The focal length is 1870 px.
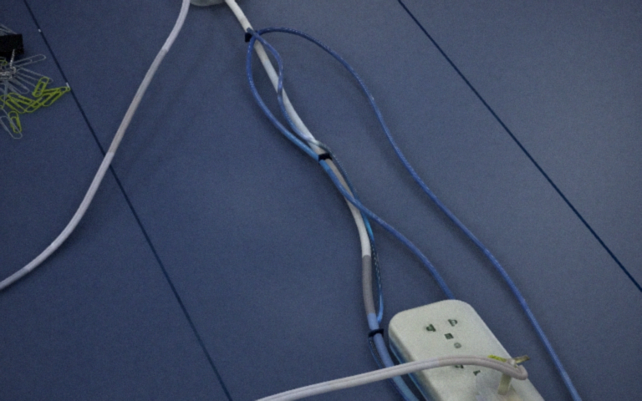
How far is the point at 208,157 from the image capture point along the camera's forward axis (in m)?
1.399

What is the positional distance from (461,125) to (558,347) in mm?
269

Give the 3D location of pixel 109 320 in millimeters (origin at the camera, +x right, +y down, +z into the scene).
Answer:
(-140, 80, 1241)

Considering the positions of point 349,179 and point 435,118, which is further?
point 435,118

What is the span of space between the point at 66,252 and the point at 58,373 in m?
0.129

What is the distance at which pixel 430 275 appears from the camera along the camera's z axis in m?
1.284

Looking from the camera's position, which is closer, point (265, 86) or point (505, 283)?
point (505, 283)

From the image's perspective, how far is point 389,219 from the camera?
133.7 cm

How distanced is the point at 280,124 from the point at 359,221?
5.36 inches

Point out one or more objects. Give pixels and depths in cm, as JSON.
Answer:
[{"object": "long white cord", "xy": [102, 168], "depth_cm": 134.9}, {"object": "black binder clip", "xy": [17, 43], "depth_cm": 151.1}, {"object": "blue cable", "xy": [349, 68], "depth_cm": 147.7}]

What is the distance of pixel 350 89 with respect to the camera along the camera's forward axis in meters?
1.478

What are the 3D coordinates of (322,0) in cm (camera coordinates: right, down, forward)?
(0.1, -17.1, 159.4)

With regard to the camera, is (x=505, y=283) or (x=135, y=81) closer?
(x=505, y=283)

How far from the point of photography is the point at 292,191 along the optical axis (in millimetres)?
1364

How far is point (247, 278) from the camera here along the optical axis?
1.279m

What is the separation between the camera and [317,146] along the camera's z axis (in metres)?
1.389

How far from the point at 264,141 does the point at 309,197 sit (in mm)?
81

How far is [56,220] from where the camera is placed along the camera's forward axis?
52.44 inches
